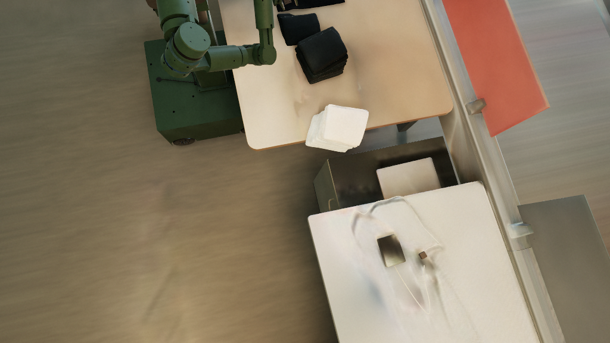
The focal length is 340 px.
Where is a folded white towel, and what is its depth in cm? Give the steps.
Location: (338, 122)
Edges: (325, 121), (365, 128)
Size in pixels = sqrt((365 - 325)^2 + (128 - 121)^2) = 41 px
Real size: about 16.0 cm
Distance = focal length * real size / size in pixels = 340 * 16.0 / 41 = 132.7 cm
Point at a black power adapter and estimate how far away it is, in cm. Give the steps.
Location: (390, 258)
Edges: (386, 235), (395, 264)
Size in pixels = sqrt((395 - 386)^2 + (264 - 235)^2) = 30 px
Real size: about 11.4 cm
Distance = focal length * real size / size in pixels = 340 * 11.4 / 30 = 129.2 cm
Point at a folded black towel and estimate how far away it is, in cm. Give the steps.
Location: (319, 47)
Edges: (305, 58), (341, 40)
Size in pixels = sqrt((341 - 305)^2 + (58 - 40)^2) = 40 px
Real size: about 16.8 cm
Distance = focal length * real size / size in pixels = 340 * 16.8 / 40 = 142.8 cm
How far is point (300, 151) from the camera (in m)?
2.197
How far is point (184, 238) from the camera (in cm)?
201.8
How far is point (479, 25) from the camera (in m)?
1.362
